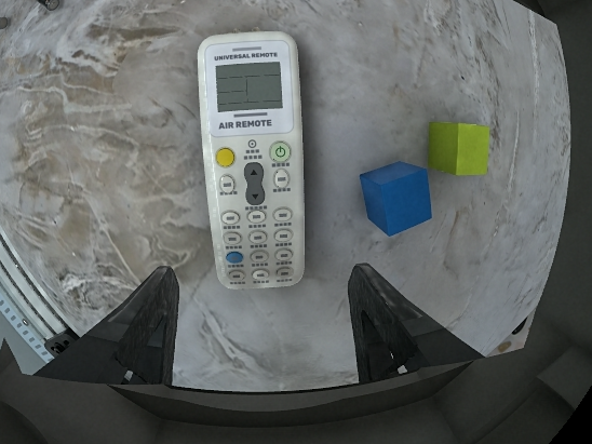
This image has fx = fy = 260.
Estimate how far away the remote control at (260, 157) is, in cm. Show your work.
Physical size ≈ 4.6 cm
Endpoints: (204, 160), (303, 155)
Size in pixels = √((303 - 204)² + (160 - 155)²) = 99 px
Distance from the camera = focal length · physical size / size in pixels = 260 · 4.6 / 99 = 12.1 cm
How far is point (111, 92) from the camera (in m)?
0.132
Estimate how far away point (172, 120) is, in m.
0.138
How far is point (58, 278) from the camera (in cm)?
16.0
